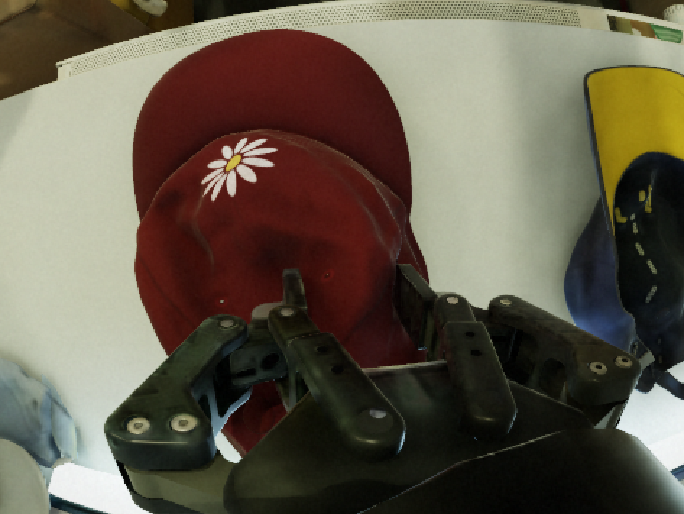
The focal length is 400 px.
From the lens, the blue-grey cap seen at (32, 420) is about 0.314 m away.
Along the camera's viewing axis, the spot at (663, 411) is 0.298 m out.
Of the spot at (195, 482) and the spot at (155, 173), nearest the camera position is the spot at (195, 482).
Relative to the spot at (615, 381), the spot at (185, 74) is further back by 0.130 m.
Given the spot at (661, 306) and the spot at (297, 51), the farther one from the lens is the spot at (661, 306).
